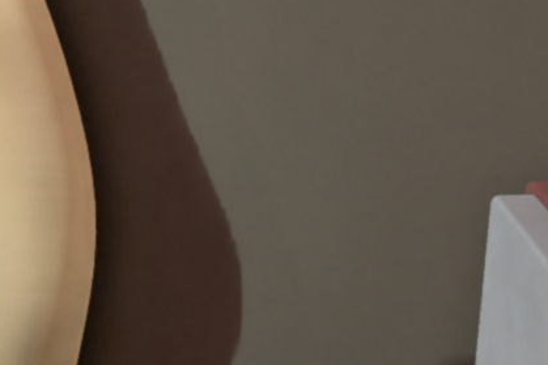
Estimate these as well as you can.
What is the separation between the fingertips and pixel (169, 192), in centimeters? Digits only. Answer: 5.0
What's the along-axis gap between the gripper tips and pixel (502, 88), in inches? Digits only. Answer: 2.1
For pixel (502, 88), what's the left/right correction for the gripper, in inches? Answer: right 1.4
